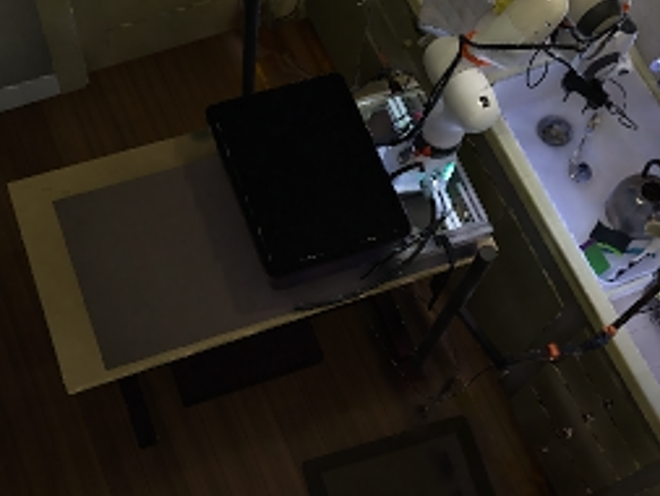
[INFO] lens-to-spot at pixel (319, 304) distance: 2.30 metres
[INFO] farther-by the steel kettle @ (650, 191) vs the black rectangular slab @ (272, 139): 0.48 metres
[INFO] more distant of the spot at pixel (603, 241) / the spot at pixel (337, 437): the spot at pixel (337, 437)
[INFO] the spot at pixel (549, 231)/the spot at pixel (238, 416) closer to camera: the spot at pixel (549, 231)
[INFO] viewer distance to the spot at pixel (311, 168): 2.30 metres
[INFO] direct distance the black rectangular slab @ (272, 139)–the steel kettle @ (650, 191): 1.23 metres
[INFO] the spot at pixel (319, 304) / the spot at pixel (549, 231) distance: 0.69 metres
